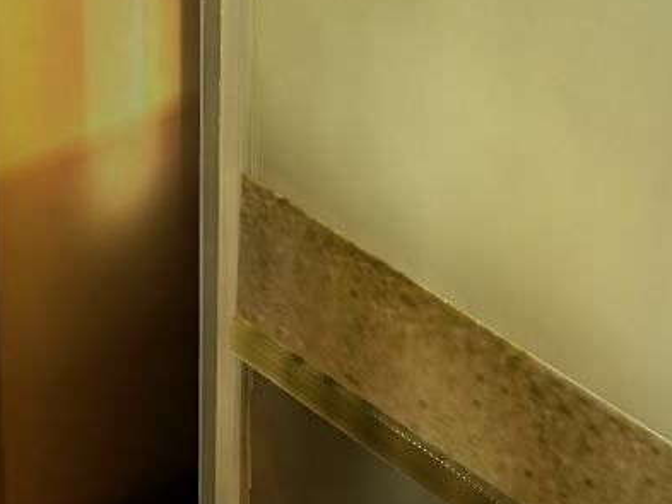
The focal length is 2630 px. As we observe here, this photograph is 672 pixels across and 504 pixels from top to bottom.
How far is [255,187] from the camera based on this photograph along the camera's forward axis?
163.8cm

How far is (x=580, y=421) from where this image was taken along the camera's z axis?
1.476 m

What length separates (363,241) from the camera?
1575 mm

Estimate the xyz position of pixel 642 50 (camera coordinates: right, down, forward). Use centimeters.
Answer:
(15.4, -10.2, 133.5)

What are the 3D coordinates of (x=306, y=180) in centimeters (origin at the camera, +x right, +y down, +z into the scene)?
(-1.8, -4.4, 159.7)

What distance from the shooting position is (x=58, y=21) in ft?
4.367

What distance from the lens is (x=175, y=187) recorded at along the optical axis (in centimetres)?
144.7

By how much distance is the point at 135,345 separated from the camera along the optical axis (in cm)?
148.2

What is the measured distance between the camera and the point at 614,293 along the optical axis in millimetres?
1418

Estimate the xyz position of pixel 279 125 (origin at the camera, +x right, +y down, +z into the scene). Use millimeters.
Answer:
(-34, -77, 1598)

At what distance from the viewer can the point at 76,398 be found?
146.6 cm

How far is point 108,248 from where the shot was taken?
4.694ft
